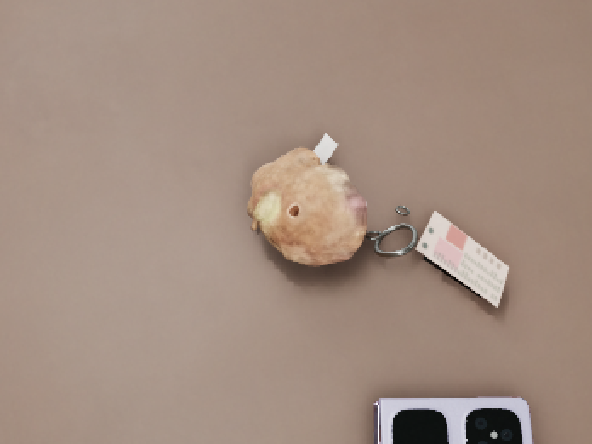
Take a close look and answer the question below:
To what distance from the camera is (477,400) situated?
574 mm

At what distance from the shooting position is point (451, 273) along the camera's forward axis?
0.622 metres

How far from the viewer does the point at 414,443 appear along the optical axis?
22.11 inches

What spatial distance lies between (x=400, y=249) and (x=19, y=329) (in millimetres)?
237

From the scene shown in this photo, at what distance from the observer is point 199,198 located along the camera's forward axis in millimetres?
666

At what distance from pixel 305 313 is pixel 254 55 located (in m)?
0.204

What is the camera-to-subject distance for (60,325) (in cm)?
62.3

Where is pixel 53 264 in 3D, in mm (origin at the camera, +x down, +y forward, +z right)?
(26, 645, -151)

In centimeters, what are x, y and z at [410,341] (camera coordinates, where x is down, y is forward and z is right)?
(7.1, 61.1, 6.8)

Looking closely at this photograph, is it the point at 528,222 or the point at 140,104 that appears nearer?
the point at 528,222

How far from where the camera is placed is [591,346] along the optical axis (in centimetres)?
60.6

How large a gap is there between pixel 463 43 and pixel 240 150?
7.06 inches

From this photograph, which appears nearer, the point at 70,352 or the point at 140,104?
the point at 70,352

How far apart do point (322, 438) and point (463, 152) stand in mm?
216

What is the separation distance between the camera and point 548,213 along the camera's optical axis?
25.70 inches

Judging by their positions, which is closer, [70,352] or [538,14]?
[70,352]

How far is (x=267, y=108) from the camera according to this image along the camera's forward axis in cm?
70.1
